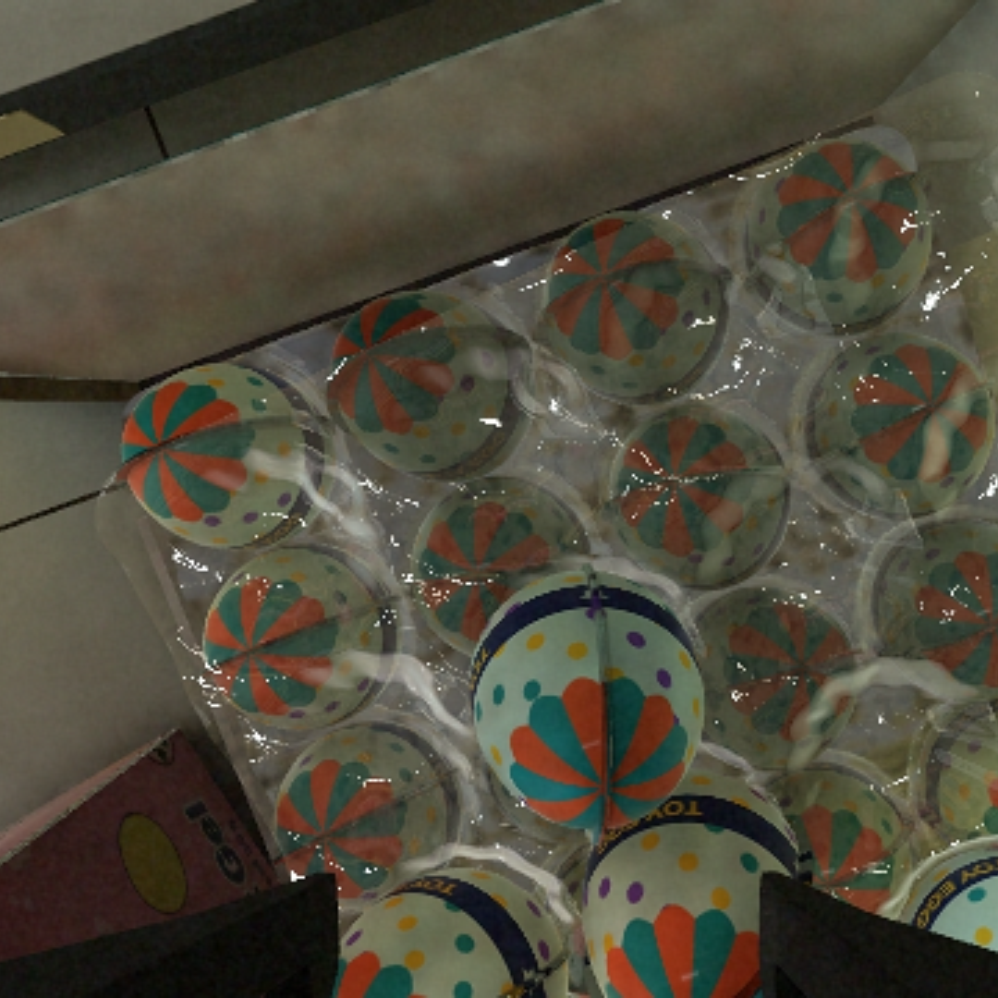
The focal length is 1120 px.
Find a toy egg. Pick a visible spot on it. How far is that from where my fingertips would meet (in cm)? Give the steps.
Where the fingertips would meet: pixel (549, 915), depth ≈ 16.0 cm
Toy egg: pixel (627, 733), depth ≈ 20.3 cm
Ahead = object depth - fingertip depth = 20.3 - 16.0 = 4.3 cm
Right of the fingertips ≈ 1.2 cm
Down from the fingertips ≈ -1.7 cm
Distance = sqrt(ahead^2 + right^2 + down^2) = sqrt(4.3^2 + 1.2^2 + (-1.7)^2) = 4.8 cm
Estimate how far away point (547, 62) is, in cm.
17.7
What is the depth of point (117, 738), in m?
0.344
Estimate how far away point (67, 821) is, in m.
0.262
